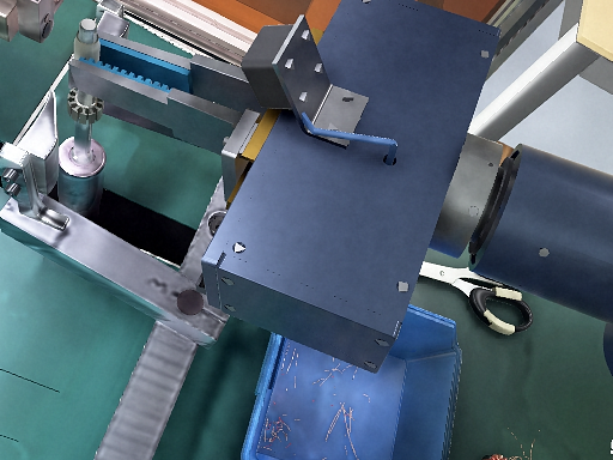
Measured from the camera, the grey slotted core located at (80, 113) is 0.319 m away.
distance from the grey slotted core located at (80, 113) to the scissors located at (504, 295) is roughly 0.338 m
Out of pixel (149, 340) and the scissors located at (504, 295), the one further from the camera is the scissors located at (504, 295).
